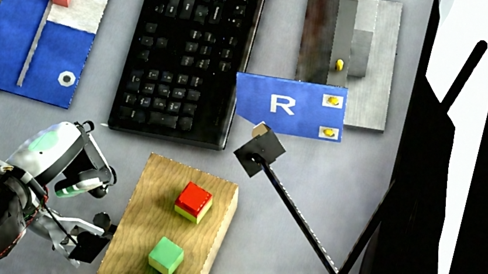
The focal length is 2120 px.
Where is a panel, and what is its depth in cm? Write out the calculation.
Position in the image: (271, 101)
Edge pixels: (236, 99), (344, 115)
Size in the image = √((344 - 236)² + (115 - 99)²) = 109 px
Real size ≈ 13.0 cm
Depth = focal length · real size / size in the image = 2120 · 13.0 / 109 = 252.8 cm
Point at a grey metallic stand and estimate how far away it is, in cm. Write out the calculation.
Position in the image: (356, 54)
Edge pixels: (306, 7), (399, 21)
Size in the image = √((399 - 306)² + (21 - 7)²) = 94 px
Real size ≈ 11.9 cm
Depth = focal length · real size / size in the image = 2120 · 11.9 / 94 = 268.4 cm
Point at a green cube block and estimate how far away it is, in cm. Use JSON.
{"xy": [164, 253], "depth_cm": 244.4}
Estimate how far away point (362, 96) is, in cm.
264.2
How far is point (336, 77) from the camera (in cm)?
245.1
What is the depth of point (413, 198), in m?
1.416
